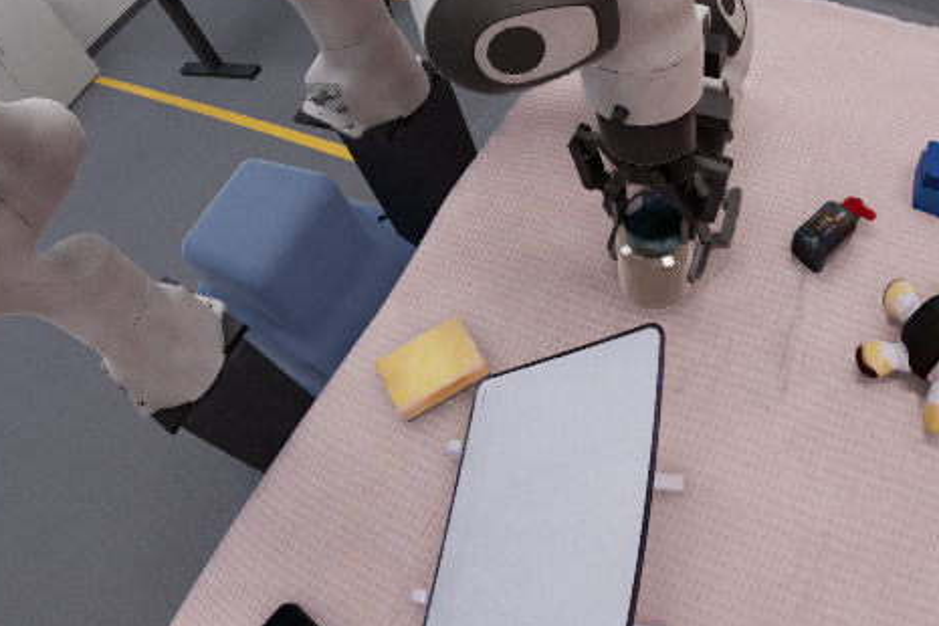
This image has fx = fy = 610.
object width the yellow sponge (cm): 9.9
farthest of the whiteboard and the jar seen at 671,273: jar
distance camera to the dark bottle seen at 816,241 (cm): 52.6
